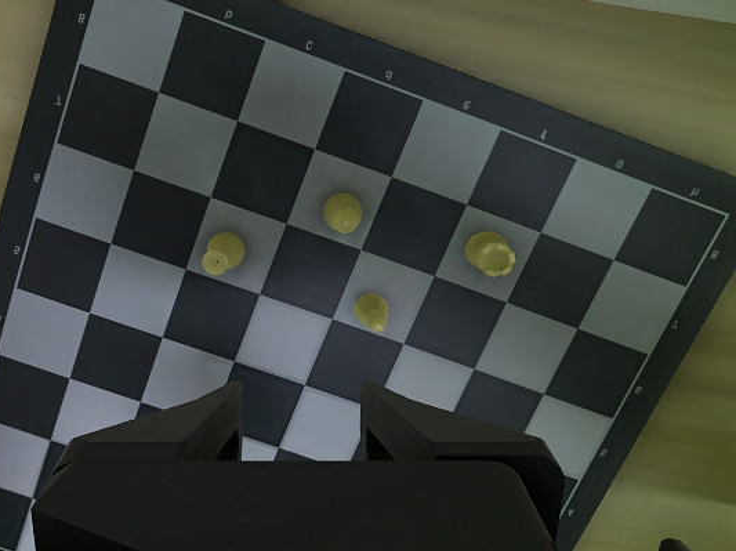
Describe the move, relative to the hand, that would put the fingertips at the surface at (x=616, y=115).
Right: 14.8cm; up: 5.9cm; forward: 16.0cm.
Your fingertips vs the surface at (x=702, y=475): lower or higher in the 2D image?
Higher.
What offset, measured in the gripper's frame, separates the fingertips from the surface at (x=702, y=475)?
Right: 21.6cm; down: 12.7cm; forward: 14.0cm.
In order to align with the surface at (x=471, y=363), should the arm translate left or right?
Right.
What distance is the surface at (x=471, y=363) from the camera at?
Approx. 32.2cm.
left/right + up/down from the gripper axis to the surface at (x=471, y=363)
Right: 8.4cm; down: 5.6cm.
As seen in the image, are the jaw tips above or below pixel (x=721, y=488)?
Above.
